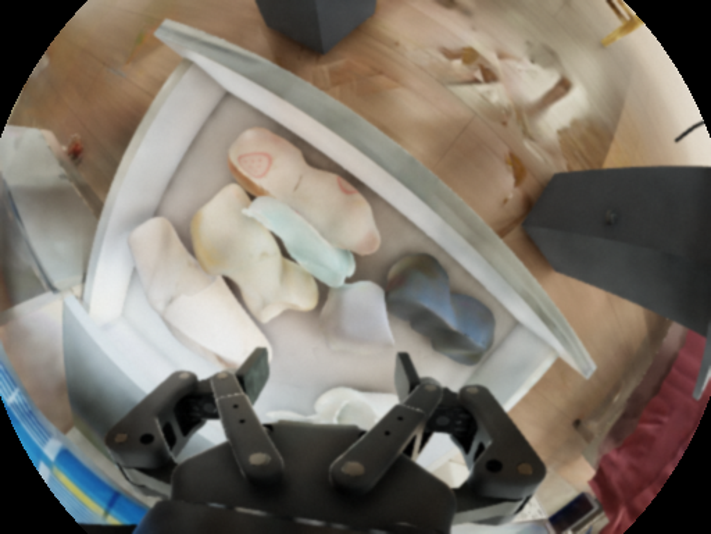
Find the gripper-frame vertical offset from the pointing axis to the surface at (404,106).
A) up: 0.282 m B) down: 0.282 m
A
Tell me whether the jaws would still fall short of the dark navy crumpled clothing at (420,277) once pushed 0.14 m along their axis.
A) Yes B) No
B
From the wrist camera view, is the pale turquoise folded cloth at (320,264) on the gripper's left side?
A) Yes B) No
A
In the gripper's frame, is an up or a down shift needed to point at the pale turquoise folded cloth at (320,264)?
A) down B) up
B
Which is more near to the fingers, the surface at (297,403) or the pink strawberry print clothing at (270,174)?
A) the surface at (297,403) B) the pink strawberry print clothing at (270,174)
B
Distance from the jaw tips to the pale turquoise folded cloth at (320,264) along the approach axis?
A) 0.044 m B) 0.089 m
A
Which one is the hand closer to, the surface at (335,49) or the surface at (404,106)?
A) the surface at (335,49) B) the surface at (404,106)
B
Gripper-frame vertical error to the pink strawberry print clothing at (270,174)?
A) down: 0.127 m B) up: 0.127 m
B
